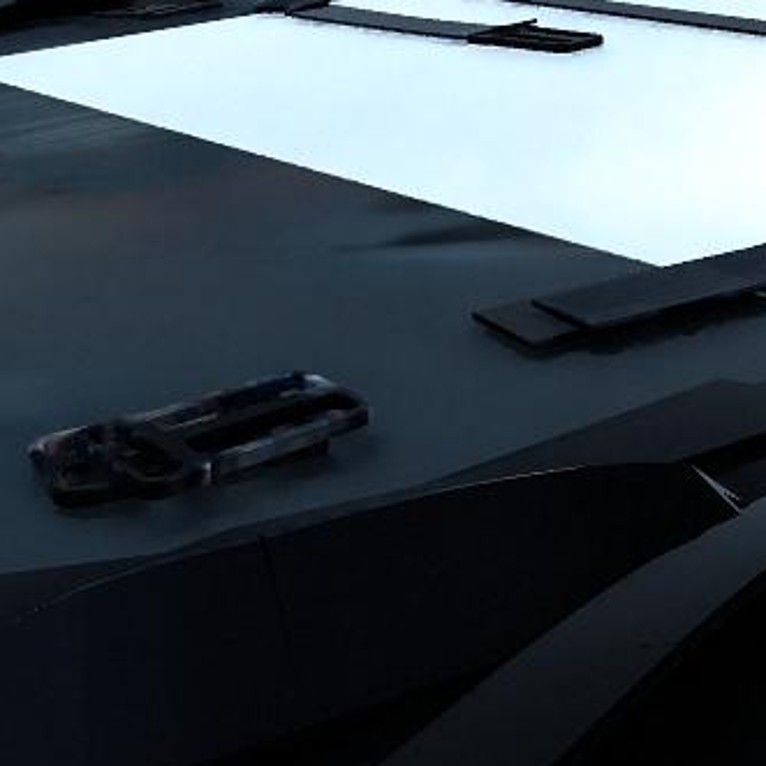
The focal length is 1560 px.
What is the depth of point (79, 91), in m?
0.435
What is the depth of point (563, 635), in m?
0.126
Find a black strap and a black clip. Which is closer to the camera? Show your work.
Black strap: pixel (209, 669), depth ≈ 12.0 cm
Black clip: pixel (167, 447), depth ≈ 19.4 cm
Depths: 12.0 < 19.4
Closer: black strap
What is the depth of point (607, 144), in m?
0.351
